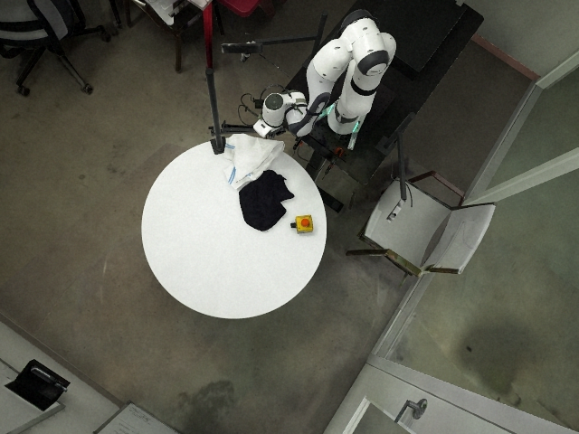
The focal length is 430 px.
Checking: how far is the white towel located at (x=244, y=161) from the black stand located at (x=218, y=140)? Tell me briefly.
Around 0.17 m.
Is distance camera to the emergency stop button located at (x=301, y=223) smaller than 1 m? Yes or no?
No
Tell me how far into the scene the white towel located at (x=244, y=161) sits, measured from the camera. Tell me briefly.
Around 2.15 m.
